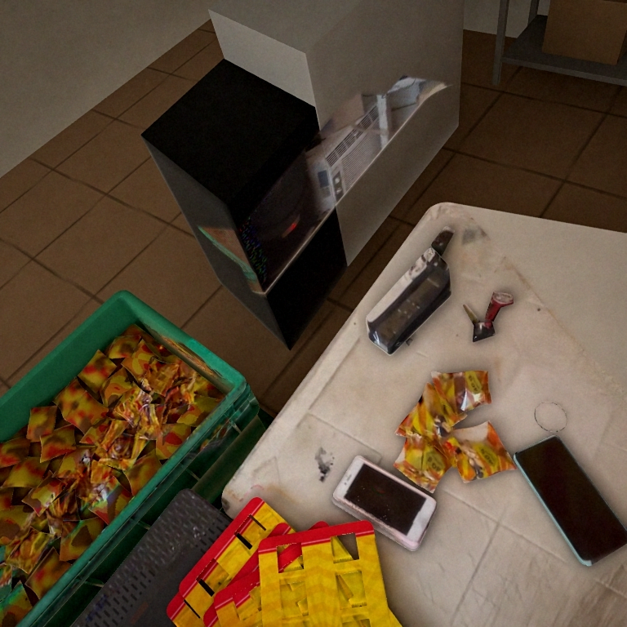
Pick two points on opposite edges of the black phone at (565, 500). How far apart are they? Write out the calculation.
Physical span ~ 7.6 cm
Endpoints: (547, 513), (593, 483)
Span in the image = sqrt((593 - 547)**2 + (513 - 483)**2) = 55 px
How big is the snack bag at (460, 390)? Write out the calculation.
Physical span ~ 7.9 cm
Endpoints: (437, 393), (489, 387)
Span in the image = sqrt((489 - 437)**2 + (393 - 387)**2) = 52 px
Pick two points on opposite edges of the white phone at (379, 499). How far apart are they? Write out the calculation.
Physical span ~ 13.7 cm
Endpoints: (342, 477), (427, 528)
Span in the image = sqrt((427 - 342)**2 + (528 - 477)**2) = 99 px
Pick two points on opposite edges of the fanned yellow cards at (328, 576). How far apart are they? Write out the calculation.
Physical span ~ 16.5 cm
Endpoints: (259, 580), (382, 573)
Span in the image = sqrt((382 - 259)**2 + (580 - 573)**2) = 123 px
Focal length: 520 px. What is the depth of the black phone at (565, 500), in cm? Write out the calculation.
Depth = focal length * physical span / span in the image = 520 * 7.6 / 55 = 71.9 cm
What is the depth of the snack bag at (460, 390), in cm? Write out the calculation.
Depth = focal length * physical span / span in the image = 520 * 7.9 / 52 = 79.0 cm
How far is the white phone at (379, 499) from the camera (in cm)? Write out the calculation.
Depth = focal length * physical span / span in the image = 520 * 13.7 / 99 = 72.0 cm
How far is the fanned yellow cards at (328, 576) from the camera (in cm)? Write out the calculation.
Depth = focal length * physical span / span in the image = 520 * 16.5 / 123 = 69.8 cm
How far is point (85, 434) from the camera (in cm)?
98.1
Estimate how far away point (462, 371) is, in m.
0.82
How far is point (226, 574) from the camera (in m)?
0.72
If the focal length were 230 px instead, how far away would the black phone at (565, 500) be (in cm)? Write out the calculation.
Depth = focal length * physical span / span in the image = 230 * 7.6 / 55 = 31.8 cm
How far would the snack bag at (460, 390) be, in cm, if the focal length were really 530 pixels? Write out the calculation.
Depth = focal length * physical span / span in the image = 530 * 7.9 / 52 = 80.5 cm
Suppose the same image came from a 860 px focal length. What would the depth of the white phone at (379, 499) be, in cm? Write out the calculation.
Depth = focal length * physical span / span in the image = 860 * 13.7 / 99 = 119.0 cm
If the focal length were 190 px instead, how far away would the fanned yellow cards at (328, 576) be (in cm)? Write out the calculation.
Depth = focal length * physical span / span in the image = 190 * 16.5 / 123 = 25.5 cm
